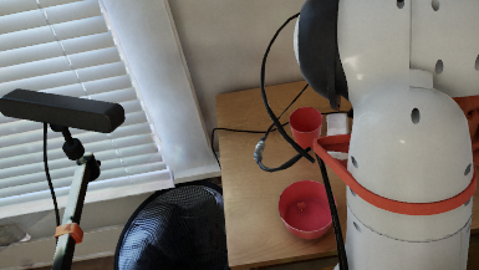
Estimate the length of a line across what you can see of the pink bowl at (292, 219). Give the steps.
Real size ≈ 12.0 cm
Edge pixels: (297, 181), (311, 238)
Size in pixels = √((311 - 297)² + (238 - 181)²) = 59 px
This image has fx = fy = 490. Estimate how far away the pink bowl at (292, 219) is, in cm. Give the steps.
Depth = focal length · real size / size in pixels = 490 · 12.0 / 59 = 99.7 cm
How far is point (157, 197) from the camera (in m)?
1.533
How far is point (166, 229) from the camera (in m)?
1.566
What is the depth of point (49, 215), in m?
1.679
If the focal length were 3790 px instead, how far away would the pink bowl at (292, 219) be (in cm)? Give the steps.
Depth = focal length · real size / size in pixels = 3790 · 12.0 / 59 = 770.8 cm
